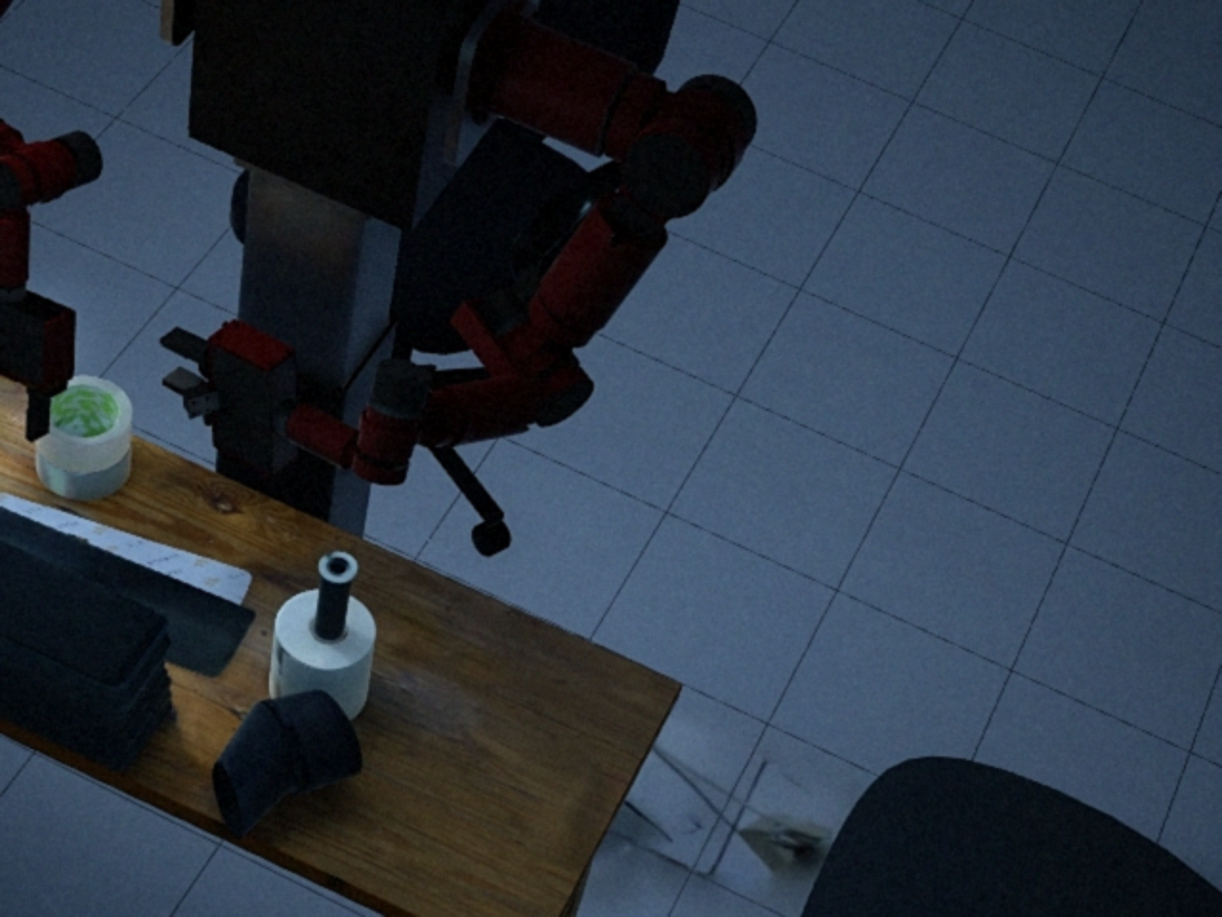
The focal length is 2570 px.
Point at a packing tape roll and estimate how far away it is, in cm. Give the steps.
Pixel: (54, 480)
Edges: (38, 475), (129, 469)
Apparent size = √((129 − 38)² + (475 − 469)²) = 91 px
Real size ≈ 10.0 cm
Depth = focal length × real size ÷ apparent size = 2570 × 10.0 ÷ 91 = 282.4 cm
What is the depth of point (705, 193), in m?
2.647
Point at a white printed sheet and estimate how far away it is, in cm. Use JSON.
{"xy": [168, 562], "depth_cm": 284.7}
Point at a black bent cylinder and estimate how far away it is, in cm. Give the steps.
Pixel: (264, 746)
Edges: (223, 752), (284, 795)
Apparent size = √((284 − 223)² + (795 − 752)²) = 75 px
Real size ≈ 7.6 cm
Depth = focal length × real size ÷ apparent size = 2570 × 7.6 ÷ 75 = 260.4 cm
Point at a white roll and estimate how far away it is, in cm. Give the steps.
Pixel: (94, 453)
Edges: (73, 471), (106, 380)
Apparent size = √((106 − 73)² + (471 − 380)²) = 97 px
Real size ≈ 11.3 cm
Depth = focal length × real size ÷ apparent size = 2570 × 11.3 ÷ 97 = 299.4 cm
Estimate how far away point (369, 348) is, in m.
3.170
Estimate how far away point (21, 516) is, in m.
2.853
